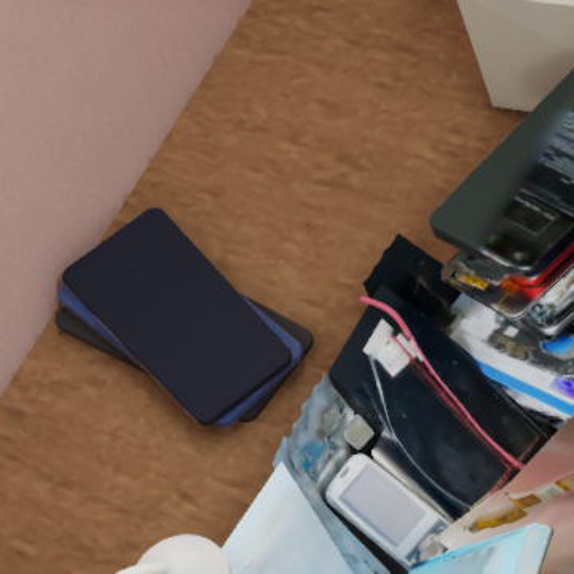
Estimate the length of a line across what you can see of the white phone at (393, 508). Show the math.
Actual size ≈ 3.7 cm
Endpoints: (370, 538), (409, 489)
Size in pixels = √((409 - 370)² + (538 - 489)²) = 63 px
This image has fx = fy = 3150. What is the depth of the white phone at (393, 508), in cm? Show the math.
Depth = focal length × actual size / size in pixels = 3150 × 3.7 / 63 = 185.0 cm
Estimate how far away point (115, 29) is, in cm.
205.4
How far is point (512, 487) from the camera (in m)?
1.837
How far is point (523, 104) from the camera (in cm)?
203.9
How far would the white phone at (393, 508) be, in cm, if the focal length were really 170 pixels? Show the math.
Depth = focal length × actual size / size in pixels = 170 × 3.7 / 63 = 10.0 cm
